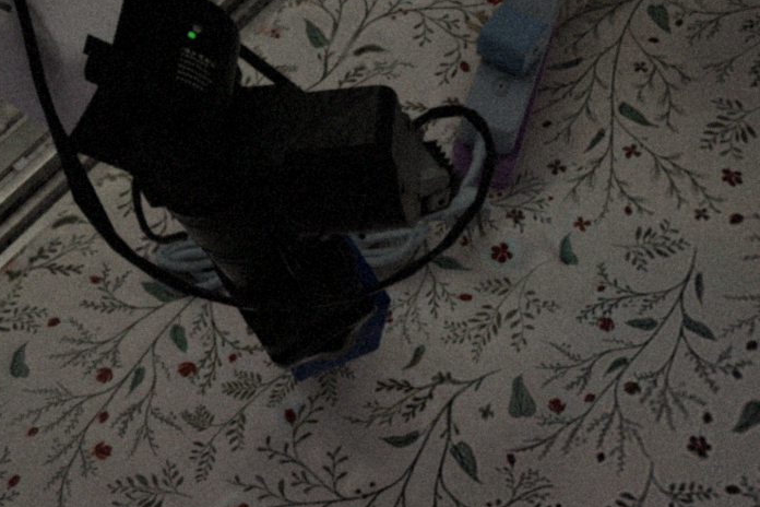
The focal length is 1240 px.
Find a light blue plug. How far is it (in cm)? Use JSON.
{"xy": [506, 31], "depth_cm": 89.9}
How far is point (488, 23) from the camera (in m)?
0.90
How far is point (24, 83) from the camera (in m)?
0.54
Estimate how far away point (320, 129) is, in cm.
58.0
